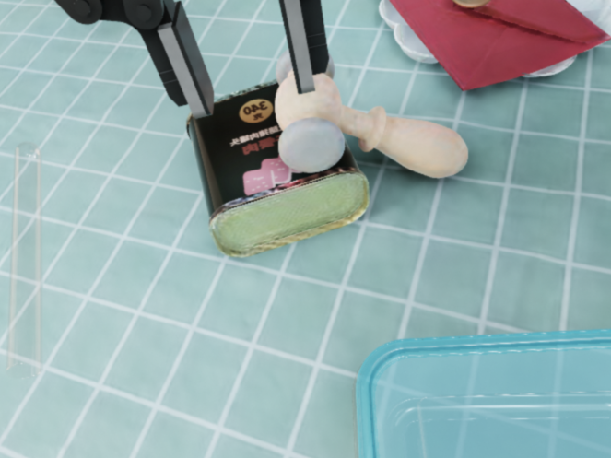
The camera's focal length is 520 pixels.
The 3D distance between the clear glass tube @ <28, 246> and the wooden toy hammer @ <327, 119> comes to 21.4 centimetres.
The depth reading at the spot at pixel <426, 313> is 29.2 centimetres.
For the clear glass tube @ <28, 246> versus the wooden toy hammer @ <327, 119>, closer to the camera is the wooden toy hammer.
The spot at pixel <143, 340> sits 30.7 centimetres from the camera.
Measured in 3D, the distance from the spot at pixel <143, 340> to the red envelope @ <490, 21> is 33.7 centimetres.
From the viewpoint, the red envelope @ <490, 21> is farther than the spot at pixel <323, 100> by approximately 12.2 centimetres.
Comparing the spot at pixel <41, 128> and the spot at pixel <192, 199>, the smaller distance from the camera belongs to the spot at pixel <192, 199>.
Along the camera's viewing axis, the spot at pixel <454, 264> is 30.7 centimetres out.
